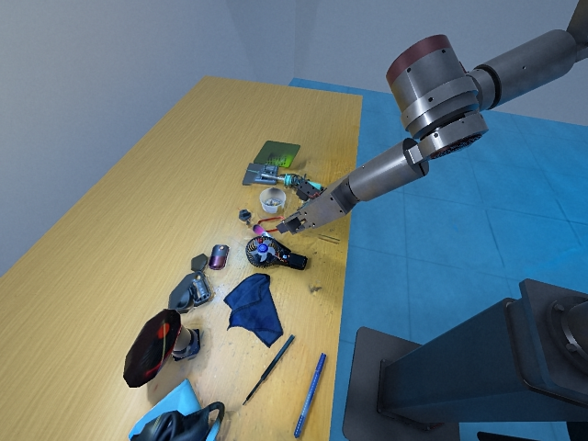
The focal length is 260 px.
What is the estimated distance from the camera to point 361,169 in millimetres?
346

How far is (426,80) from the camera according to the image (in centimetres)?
25.1

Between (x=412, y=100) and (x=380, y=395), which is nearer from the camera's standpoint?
(x=412, y=100)

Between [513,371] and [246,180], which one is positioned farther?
[246,180]

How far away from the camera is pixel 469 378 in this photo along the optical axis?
537 mm

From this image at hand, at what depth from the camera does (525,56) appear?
427 millimetres

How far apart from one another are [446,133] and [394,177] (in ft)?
0.244

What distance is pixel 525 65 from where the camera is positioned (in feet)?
1.398

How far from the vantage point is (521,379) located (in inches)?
16.48

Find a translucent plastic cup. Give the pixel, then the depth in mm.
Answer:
(274, 194), 707 mm

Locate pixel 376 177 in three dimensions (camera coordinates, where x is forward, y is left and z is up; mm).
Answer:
(325, -104, 54)

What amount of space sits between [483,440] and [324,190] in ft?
3.932

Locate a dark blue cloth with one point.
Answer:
(252, 312)

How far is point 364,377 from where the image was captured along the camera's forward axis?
3.498ft

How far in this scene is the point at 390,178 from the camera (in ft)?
1.029

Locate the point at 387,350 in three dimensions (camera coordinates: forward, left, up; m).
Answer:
(1.132, -0.410, -0.572)

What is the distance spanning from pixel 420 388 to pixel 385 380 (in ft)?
1.132

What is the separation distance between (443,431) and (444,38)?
127.1cm

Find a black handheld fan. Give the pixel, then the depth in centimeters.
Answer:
(293, 258), 57.2 centimeters

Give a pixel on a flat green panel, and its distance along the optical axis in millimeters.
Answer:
(273, 153), 831 millimeters

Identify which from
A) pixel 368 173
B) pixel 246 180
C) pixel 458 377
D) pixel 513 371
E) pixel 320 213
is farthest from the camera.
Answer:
pixel 246 180
